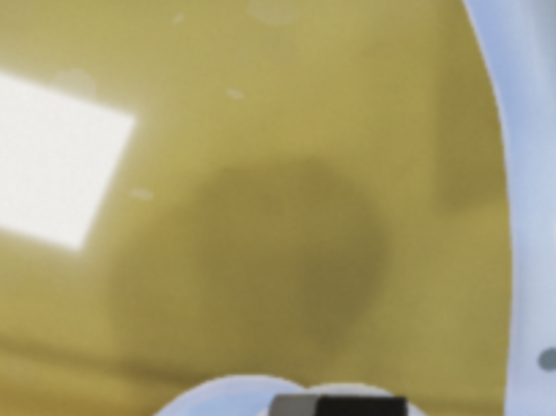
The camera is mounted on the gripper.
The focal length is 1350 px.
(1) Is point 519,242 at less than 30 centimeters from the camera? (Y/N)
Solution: Y
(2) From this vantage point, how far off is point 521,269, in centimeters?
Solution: 19.9
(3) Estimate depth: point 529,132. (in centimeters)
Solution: 19.3
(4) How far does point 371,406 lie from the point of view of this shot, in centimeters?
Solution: 14.7
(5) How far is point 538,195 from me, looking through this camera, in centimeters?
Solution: 19.6
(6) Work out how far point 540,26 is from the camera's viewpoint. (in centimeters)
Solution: 19.0
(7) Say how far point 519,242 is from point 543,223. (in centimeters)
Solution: 0.5
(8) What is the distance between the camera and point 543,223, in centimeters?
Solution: 19.8
